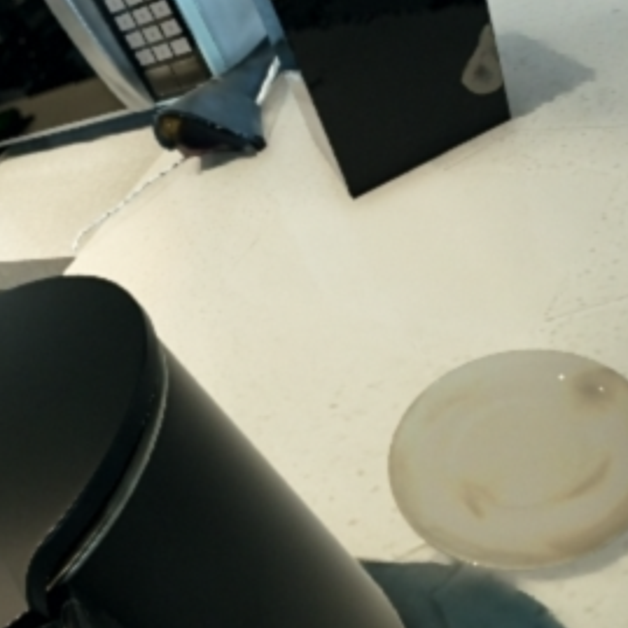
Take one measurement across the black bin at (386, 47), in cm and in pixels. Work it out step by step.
Physical size ≈ 14.9 cm
Opposite edges: (290, 84), (492, 21)
Size in pixels = √((492 - 290)² + (84 - 21)²) = 212 px
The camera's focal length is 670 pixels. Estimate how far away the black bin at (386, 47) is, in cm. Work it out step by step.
Distance from the camera = focal length · physical size / size in pixels = 670 · 14.9 / 212 = 47.1 cm
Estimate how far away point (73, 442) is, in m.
0.133
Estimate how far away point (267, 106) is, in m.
0.702
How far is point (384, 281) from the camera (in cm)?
42.8
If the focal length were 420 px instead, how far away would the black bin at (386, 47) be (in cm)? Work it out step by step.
Distance from the camera = focal length · physical size / size in pixels = 420 · 14.9 / 212 = 29.5 cm
